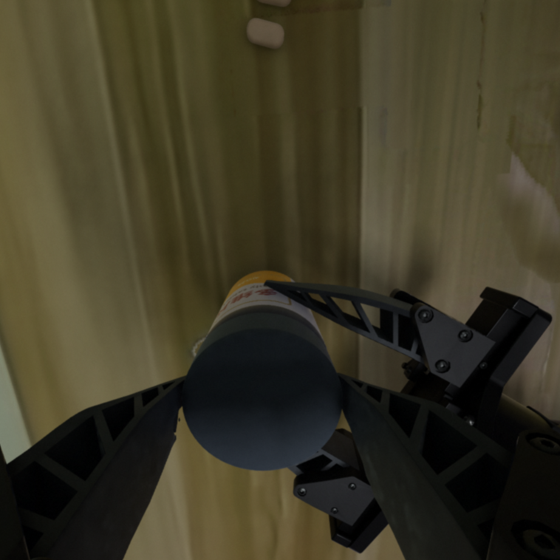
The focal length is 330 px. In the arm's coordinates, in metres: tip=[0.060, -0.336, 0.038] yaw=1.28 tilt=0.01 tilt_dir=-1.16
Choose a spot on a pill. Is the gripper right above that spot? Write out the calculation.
Pill: pixel (254, 29)
Going straight down, the gripper lands at: (266, 308)
Error right in the picture ≈ -0.003 m
Error up in the picture ≈ 0.144 m
Picture right, in the arm's axes = (cos(yaw), sin(yaw)) = (cos(1.28), sin(1.28)) = (0.287, 0.958)
Picture up, in the arm's axes = (-sin(yaw), cos(yaw)) = (-0.958, 0.287)
Move = error right × picture right + error up × picture up = -0.003 × (0.287, 0.958) + 0.144 × (-0.958, 0.287) = (-0.139, 0.038) m
Target = tip + move = (0.060, -0.336) + (-0.139, 0.038) = (-0.079, -0.298) m
Distance to move = √((-0.139)² + 0.038²) = 0.144 m
Lined up (within 0.02 m)? 0.144 ≥ 0.02, so no
